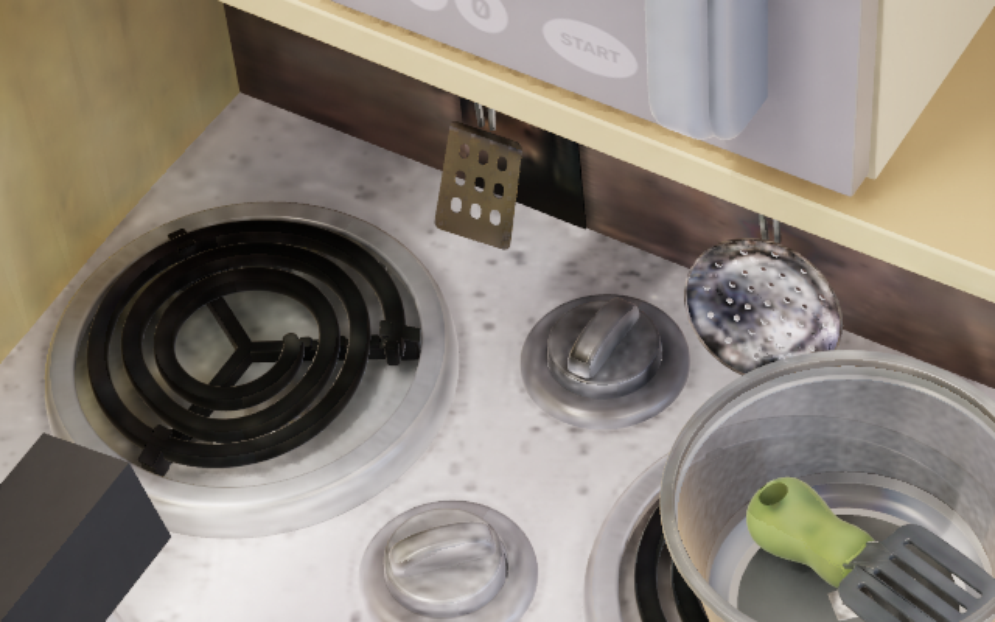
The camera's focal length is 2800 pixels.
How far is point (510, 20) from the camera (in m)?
0.640
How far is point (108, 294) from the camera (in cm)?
91.8
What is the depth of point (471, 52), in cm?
65.6
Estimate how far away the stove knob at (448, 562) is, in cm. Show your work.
Real size ≈ 3.7 cm
Edges: (384, 562), (505, 562)
Size in pixels = 505 - 384 = 121 px
Depth = focal length * real size / size in pixels = 2800 * 3.7 / 121 = 85.6 cm
